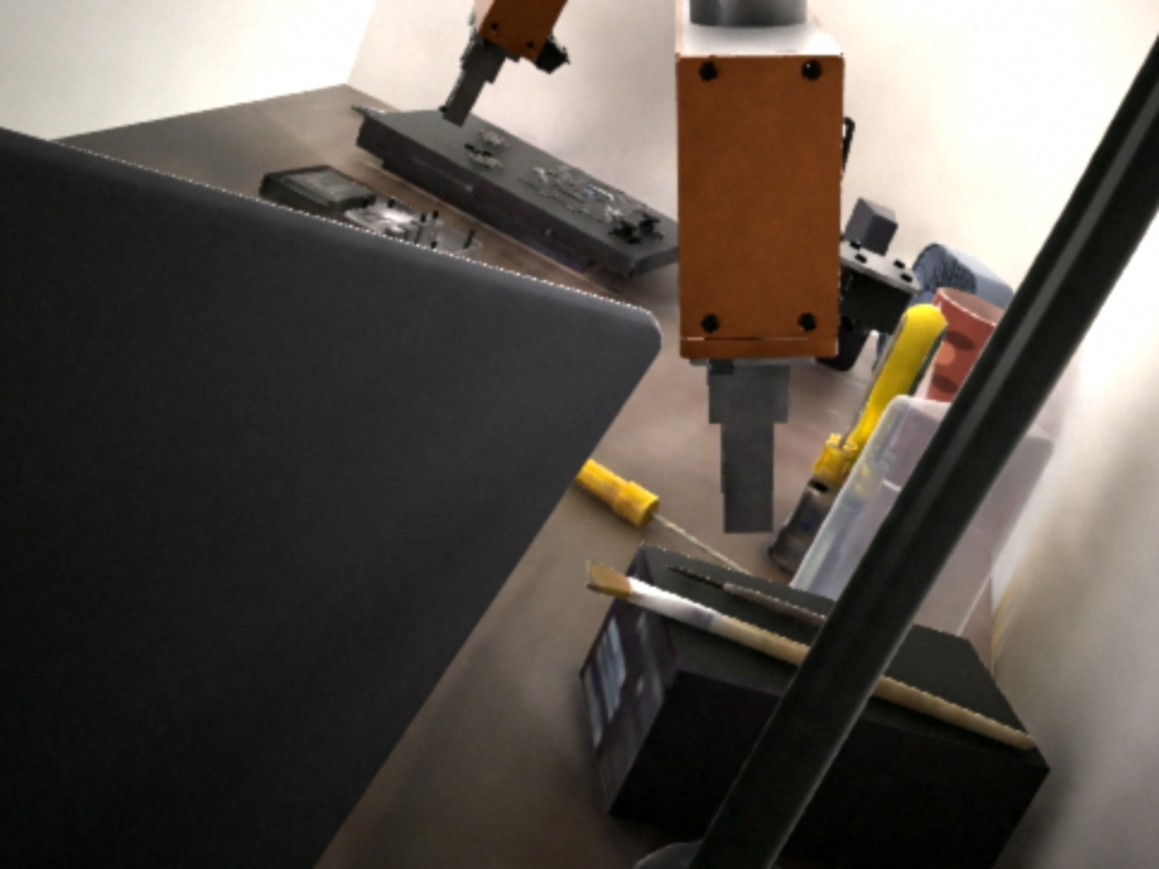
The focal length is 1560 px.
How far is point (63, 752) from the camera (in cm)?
28.0
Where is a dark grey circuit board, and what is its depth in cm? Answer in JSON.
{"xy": [566, 178], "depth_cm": 122.2}
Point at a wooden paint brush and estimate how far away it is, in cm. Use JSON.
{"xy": [688, 611], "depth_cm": 54.2}
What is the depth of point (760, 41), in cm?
42.8
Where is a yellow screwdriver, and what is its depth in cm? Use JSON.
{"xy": [592, 475], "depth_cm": 76.7}
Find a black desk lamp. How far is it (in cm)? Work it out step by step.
Pixel: (1057, 293)
Edges: (970, 372), (1040, 411)
Apparent size = √((1040 − 970)² + (411 − 372)²) = 80 px
Physical size ≈ 1.1 cm
Depth = focal length × physical size ÷ apparent size = 1560 × 1.1 ÷ 80 = 21.5 cm
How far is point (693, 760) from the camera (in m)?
0.528
